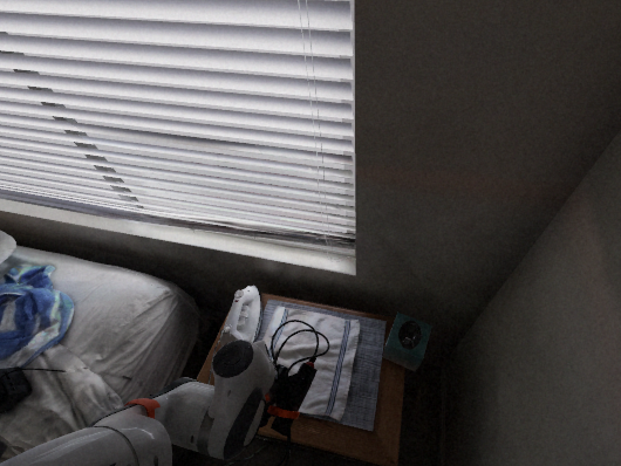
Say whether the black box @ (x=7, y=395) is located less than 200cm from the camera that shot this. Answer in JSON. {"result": true}
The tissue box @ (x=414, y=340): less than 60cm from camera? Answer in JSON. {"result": false}
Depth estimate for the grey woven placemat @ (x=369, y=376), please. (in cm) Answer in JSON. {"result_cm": 96.5}
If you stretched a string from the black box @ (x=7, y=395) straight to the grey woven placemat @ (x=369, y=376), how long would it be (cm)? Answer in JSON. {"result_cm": 103.7}
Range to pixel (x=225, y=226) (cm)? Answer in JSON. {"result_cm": 114.3}
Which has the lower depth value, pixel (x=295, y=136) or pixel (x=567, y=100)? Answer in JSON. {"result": "pixel (x=567, y=100)"}
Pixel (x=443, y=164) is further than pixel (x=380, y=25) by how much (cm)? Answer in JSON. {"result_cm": 15.2}
